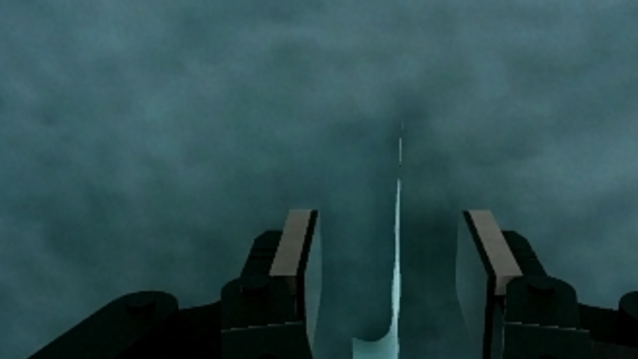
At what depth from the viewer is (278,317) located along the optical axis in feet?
0.377

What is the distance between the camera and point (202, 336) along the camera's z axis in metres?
0.120

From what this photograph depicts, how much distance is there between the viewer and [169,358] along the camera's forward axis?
0.118 meters

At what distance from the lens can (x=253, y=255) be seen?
15.0 centimetres

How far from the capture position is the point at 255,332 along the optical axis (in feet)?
0.332

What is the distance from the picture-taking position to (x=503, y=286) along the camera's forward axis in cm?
12.9

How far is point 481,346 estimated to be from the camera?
13.5 centimetres

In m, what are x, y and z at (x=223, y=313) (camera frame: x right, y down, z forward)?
(-0.015, 0.022, 0.117)

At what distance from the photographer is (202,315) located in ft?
0.415

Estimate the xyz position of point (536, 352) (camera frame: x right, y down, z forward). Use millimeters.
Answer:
(30, 24, 94)

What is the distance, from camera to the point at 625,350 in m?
0.112

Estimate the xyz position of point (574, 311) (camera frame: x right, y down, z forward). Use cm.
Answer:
(4.2, 2.2, 11.3)
